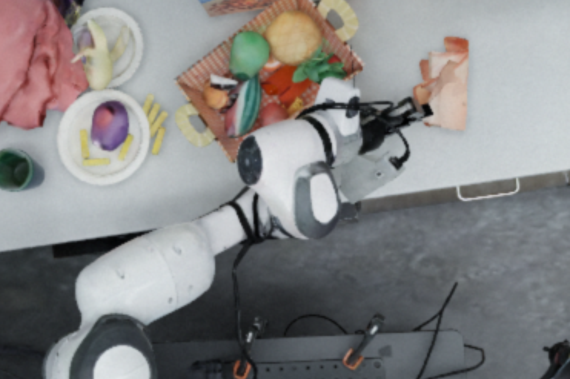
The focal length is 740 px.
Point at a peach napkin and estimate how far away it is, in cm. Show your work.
Pixel: (438, 74)
Edges: (439, 127), (442, 52)
Size in the image = √((442 − 439)² + (127 − 52)²) = 75 px
True size ≈ 13.2 cm
Distance from the camera = focal length × true size ÷ size in the image = 740 × 13.2 ÷ 75 = 130.2 cm
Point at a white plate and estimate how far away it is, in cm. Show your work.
Pixel: (119, 172)
Edges: (69, 171), (138, 103)
Size in the image = √((138 − 69)² + (171 − 103)²) = 97 px
True size ≈ 18.2 cm
Distance from the camera = focal length × true size ÷ size in the image = 740 × 18.2 ÷ 97 = 138.8 cm
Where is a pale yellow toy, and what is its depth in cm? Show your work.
Pixel: (100, 68)
Edges: (90, 85), (102, 29)
Size in the image = √((102 − 90)² + (85 − 29)²) = 57 px
True size ≈ 10.3 cm
Distance from the camera = focal length × true size ÷ size in the image = 740 × 10.3 ÷ 57 = 133.7 cm
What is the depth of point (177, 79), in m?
1.25
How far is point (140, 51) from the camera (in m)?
1.35
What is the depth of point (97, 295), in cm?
91.0
